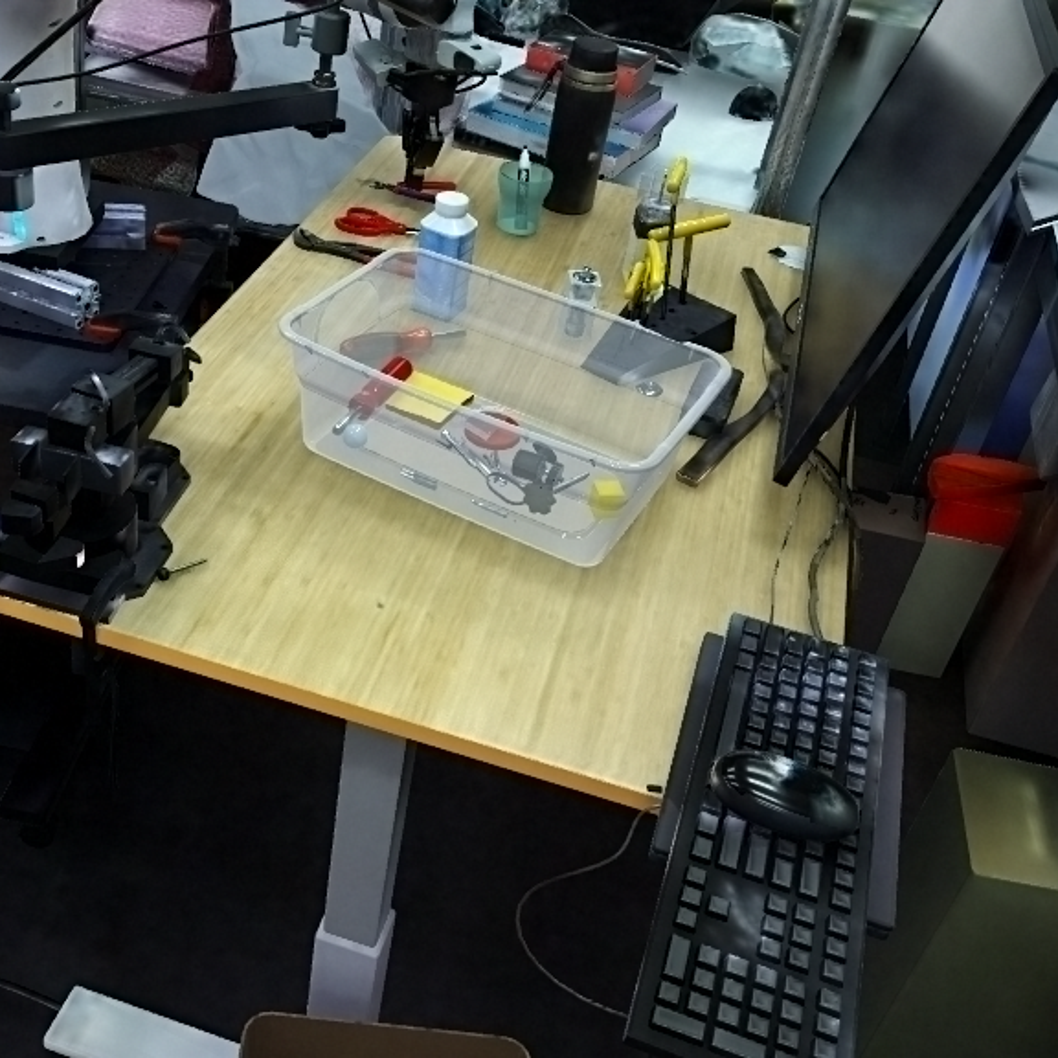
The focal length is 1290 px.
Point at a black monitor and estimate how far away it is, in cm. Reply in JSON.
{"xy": [924, 197], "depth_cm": 119.5}
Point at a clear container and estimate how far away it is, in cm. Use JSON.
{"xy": [463, 333], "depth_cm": 142.0}
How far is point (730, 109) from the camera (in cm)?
245.1
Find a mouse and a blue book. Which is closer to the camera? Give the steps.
Mouse: at (810, 807), depth ~ 90.5 cm
Blue book: at (482, 125), depth ~ 211.4 cm
Depths: 90.5 < 211.4
Closer to the camera: mouse
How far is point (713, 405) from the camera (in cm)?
142.7
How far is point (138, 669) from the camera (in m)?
2.160
